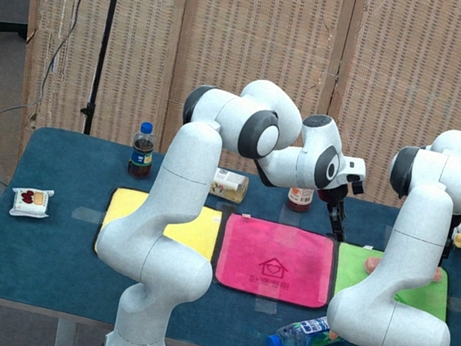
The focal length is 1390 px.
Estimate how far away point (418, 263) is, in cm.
279.2
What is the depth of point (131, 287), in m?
2.96
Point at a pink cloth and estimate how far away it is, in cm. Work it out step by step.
Position in the image: (290, 257)
Edge pixels: (218, 255), (331, 280)
Apparent size = √((331 − 218)² + (280 − 255)²) = 116 px
Physical size ≈ 29.1 cm
Distance = focal length × physical size / apparent size = 1390 × 29.1 / 116 = 348.7 cm
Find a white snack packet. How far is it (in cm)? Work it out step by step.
Position in the image: (39, 200)
Edge pixels: (14, 201), (47, 204)
Apparent size = √((47 − 14)² + (204 − 201)²) = 33 px
Physical size ≈ 8.3 cm
Distance = focal length × physical size / apparent size = 1390 × 8.3 / 33 = 349.6 cm
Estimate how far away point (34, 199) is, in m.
3.48
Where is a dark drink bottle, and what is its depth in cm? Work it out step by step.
Position in the image: (140, 157)
Edge pixels: (132, 152), (151, 155)
Apparent size = √((151 − 132)² + (155 − 152)²) = 19 px
Physical size ≈ 5.1 cm
Distance = focal length × physical size / apparent size = 1390 × 5.1 / 19 = 373.1 cm
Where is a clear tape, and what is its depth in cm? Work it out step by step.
Position in the image: (83, 214)
Edge pixels: (73, 211), (101, 218)
Apparent size = √((101 − 73)² + (218 − 211)²) = 29 px
Physical size ≈ 7.5 cm
Distance = focal length × physical size / apparent size = 1390 × 7.5 / 29 = 359.5 cm
